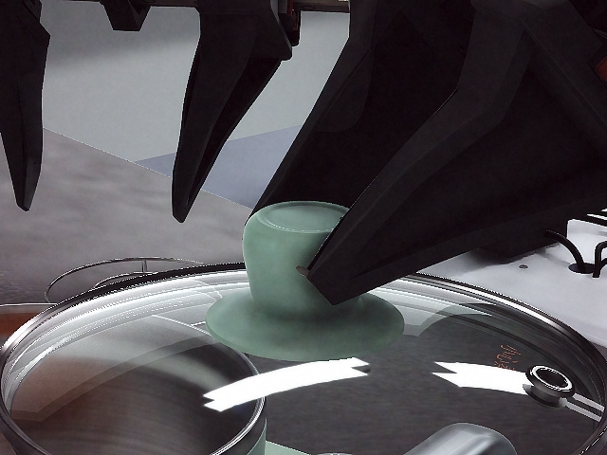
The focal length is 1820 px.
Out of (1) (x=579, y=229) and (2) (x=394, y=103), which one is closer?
(2) (x=394, y=103)

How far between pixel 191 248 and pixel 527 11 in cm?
76.4

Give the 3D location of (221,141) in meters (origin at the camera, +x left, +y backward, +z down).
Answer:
(0.031, -0.676, -0.032)

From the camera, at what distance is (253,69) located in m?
0.691

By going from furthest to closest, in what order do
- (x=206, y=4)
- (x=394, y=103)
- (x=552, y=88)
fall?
(x=206, y=4)
(x=394, y=103)
(x=552, y=88)

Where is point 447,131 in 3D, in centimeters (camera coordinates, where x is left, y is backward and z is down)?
(-3.3, -41.7, -2.2)

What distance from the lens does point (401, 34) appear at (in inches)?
18.39

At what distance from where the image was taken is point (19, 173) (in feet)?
2.173

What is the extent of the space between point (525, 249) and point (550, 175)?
0.706 metres

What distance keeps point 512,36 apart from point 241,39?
0.255 metres

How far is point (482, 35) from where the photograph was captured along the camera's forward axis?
414 mm

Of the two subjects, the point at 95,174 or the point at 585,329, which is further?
the point at 95,174

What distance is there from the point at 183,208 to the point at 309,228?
0.735 ft

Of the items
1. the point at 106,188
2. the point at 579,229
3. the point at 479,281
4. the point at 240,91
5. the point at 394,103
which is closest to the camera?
the point at 394,103

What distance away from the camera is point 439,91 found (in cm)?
47.5

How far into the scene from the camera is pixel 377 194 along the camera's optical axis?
423 mm

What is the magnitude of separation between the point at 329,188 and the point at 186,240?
0.701m

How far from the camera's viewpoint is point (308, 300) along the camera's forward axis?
1.437 ft

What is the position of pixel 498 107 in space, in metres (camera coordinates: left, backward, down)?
(-0.044, -0.410, -0.027)

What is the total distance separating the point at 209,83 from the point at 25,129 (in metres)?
0.070

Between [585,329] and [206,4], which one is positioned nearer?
[206,4]

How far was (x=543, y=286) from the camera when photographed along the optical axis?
109.4 centimetres

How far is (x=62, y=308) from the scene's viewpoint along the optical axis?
49.6cm
